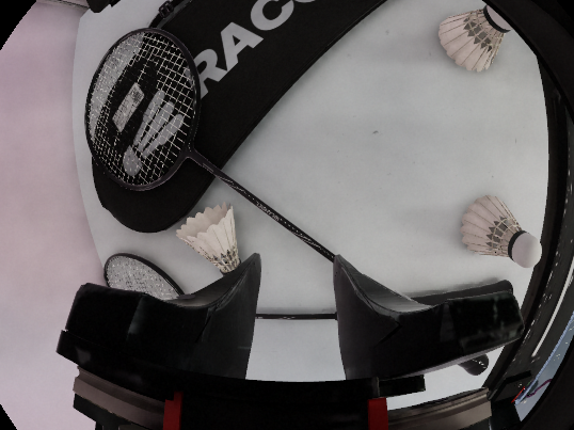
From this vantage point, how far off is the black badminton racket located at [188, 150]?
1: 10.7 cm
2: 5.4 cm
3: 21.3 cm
3
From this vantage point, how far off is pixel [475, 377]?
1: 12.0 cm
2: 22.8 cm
2
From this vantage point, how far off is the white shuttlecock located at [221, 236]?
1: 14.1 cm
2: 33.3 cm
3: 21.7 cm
3
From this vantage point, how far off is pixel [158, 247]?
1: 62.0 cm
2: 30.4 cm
2
